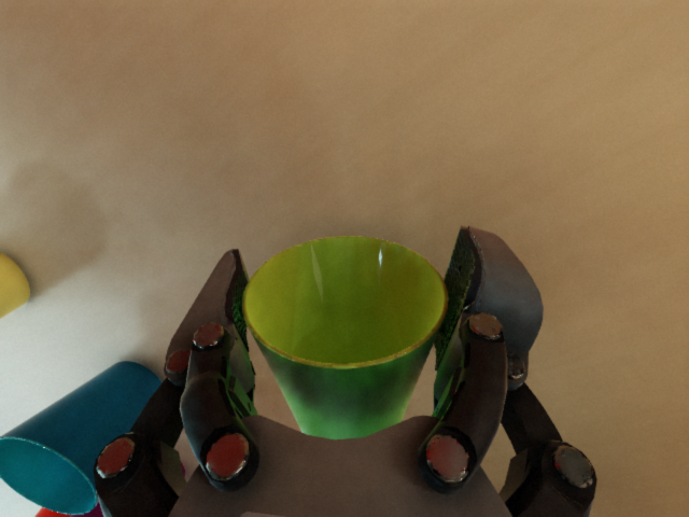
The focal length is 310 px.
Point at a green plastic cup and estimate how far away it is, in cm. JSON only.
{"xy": [341, 334], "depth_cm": 17.0}
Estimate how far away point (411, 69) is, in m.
0.15
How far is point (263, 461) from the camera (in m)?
0.06
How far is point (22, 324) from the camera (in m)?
0.27
